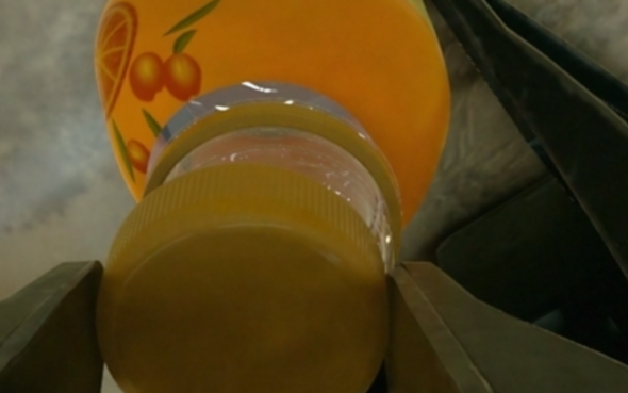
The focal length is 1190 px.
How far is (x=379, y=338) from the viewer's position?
159mm

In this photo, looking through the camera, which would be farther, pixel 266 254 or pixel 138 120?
pixel 138 120

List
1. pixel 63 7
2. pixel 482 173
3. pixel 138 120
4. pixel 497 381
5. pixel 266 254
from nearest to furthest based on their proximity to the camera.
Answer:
pixel 497 381 → pixel 266 254 → pixel 138 120 → pixel 63 7 → pixel 482 173

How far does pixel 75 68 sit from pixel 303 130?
0.398ft

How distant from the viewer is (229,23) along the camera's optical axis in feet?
0.639

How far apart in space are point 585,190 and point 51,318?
120 millimetres

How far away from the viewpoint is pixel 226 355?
0.523 ft

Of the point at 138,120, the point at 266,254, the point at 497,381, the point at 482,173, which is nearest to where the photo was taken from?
the point at 497,381

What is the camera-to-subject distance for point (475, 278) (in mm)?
274

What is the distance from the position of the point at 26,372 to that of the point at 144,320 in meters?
0.034

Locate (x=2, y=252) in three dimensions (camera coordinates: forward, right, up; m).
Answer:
(0.305, -0.080, -0.015)

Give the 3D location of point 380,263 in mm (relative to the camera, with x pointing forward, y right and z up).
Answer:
(163, 9, -9)

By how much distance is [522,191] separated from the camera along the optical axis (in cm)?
30.1

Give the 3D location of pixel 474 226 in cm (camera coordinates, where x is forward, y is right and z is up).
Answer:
(29.4, 4.0, -0.7)

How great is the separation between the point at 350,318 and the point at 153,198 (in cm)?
3.1

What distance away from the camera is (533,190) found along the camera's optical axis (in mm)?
290

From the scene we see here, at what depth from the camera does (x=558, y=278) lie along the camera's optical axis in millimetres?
253

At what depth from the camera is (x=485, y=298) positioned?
264 mm

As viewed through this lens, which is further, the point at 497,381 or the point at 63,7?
the point at 63,7

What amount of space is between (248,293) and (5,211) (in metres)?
0.161

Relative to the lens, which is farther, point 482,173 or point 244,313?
point 482,173

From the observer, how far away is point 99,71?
0.677 feet

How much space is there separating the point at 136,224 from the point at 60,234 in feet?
0.500
